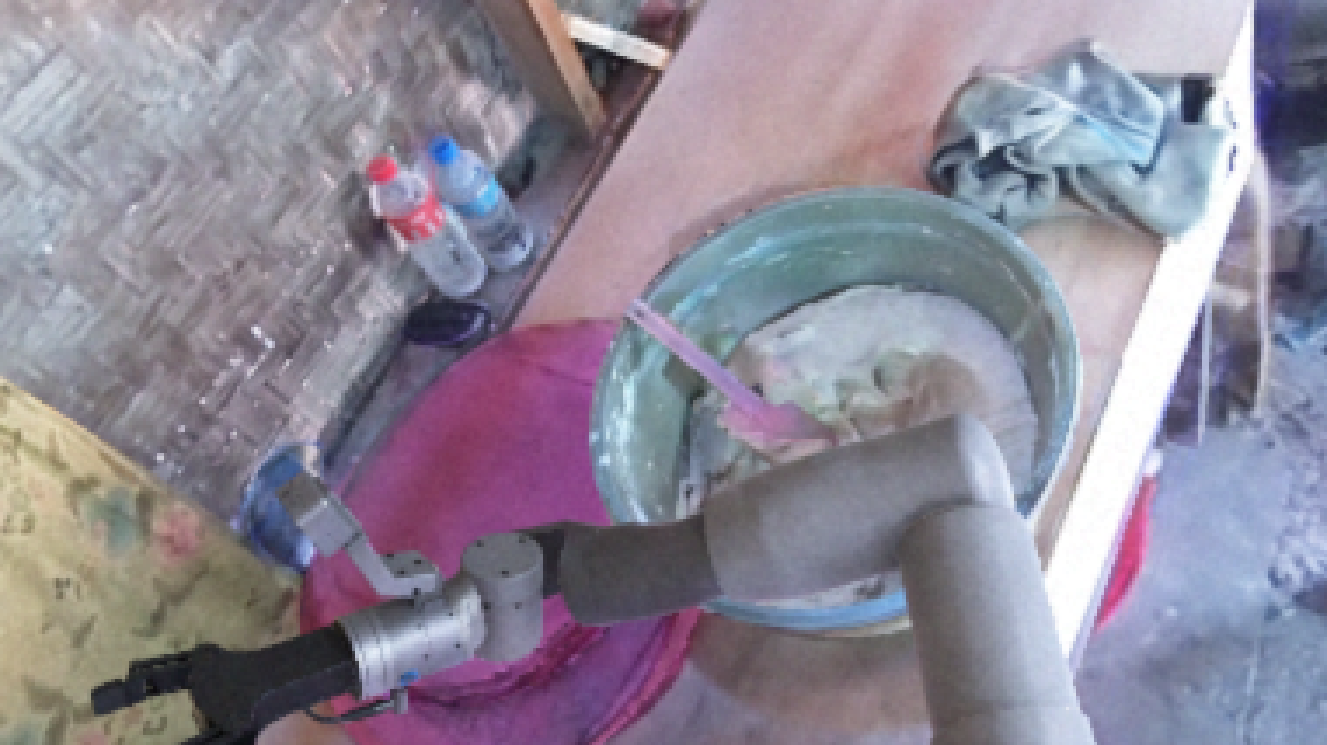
1. Please estimate the real-world length of the grey cloth, taking its longest visible dimension. [centimeters]
30 centimeters
2. which of the clear bottle at (x=444, y=238) and the pink plastic spatula does the camera see from farther away
the clear bottle
